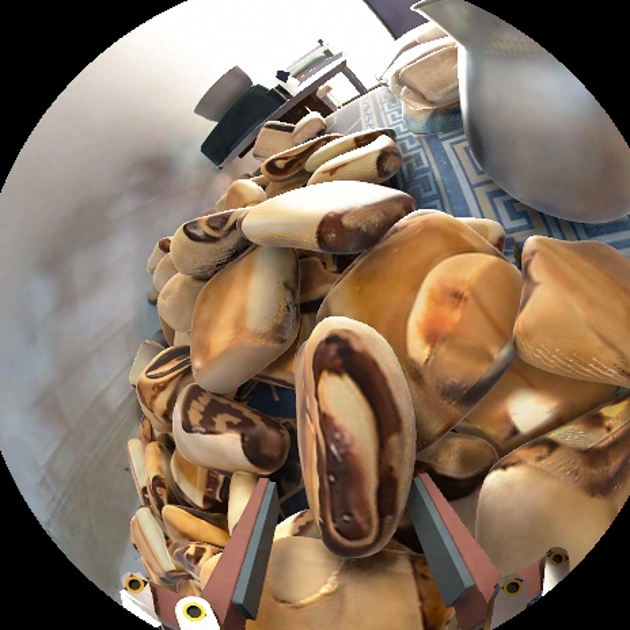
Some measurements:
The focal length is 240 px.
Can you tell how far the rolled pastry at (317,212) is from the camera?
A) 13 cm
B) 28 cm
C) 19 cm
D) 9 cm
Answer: A
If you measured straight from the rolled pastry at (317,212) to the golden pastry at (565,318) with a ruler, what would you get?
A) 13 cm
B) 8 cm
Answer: A
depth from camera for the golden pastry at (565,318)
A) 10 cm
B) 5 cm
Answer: B
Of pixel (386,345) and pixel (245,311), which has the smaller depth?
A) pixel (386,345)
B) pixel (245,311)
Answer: A
